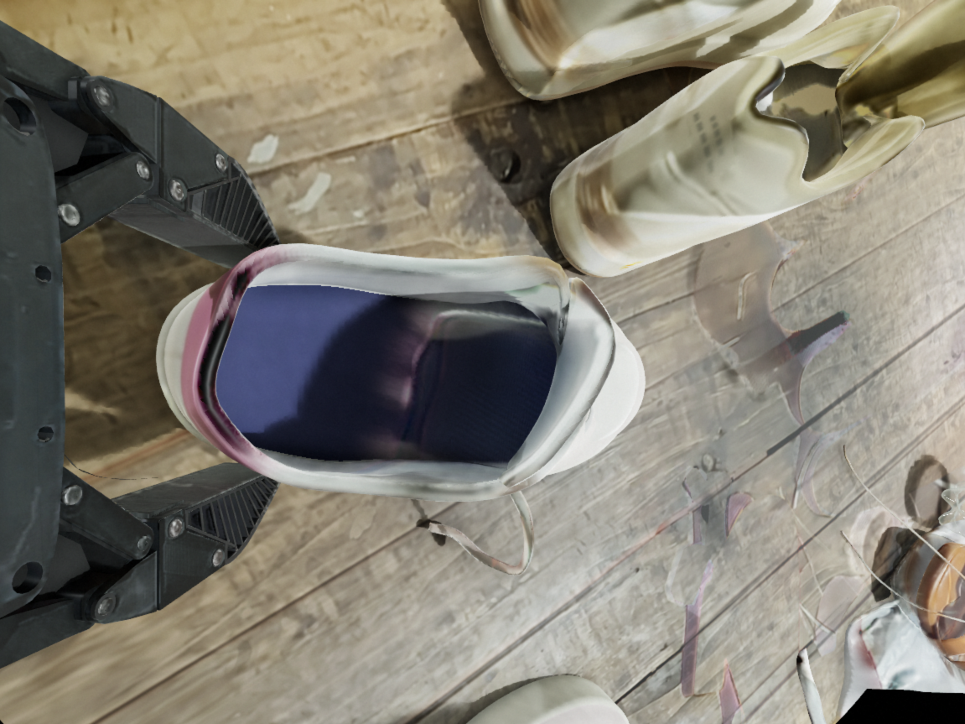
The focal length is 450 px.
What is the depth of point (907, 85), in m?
0.258
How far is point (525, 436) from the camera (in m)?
0.247
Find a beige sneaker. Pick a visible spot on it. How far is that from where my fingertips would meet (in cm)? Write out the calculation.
Where the fingertips would meet: pixel (271, 368), depth: about 19.4 cm
Beige sneaker: pixel (715, 183), depth: about 21.1 cm
Forward = object depth - fingertip depth = 21.1 - 19.4 = 1.7 cm
Right of the fingertips: about 20.2 cm
Down from the fingertips: about -8.8 cm
Total distance = sqrt(forward^2 + right^2 + down^2) = sqrt(1.7^2 + 20.2^2 + (-8.8)^2) = 22.1 cm
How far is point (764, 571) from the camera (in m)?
0.387
